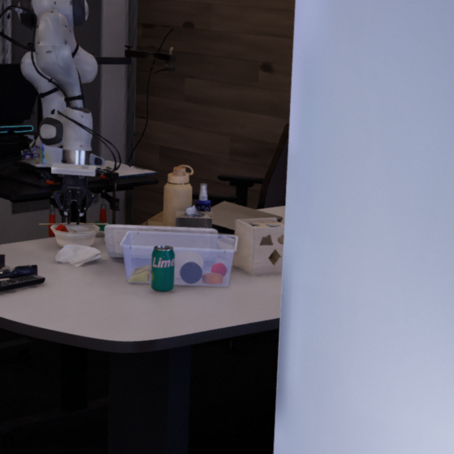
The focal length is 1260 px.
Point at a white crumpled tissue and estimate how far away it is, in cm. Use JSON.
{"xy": [68, 251], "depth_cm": 377.1}
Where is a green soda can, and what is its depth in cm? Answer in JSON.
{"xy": [159, 279], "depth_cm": 345.1}
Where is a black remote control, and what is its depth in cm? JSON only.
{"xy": [6, 286], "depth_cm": 338.8}
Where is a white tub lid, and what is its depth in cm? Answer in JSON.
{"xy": [115, 236], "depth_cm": 373.2}
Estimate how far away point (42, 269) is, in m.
3.671
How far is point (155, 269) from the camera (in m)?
3.450
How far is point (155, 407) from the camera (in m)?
3.670
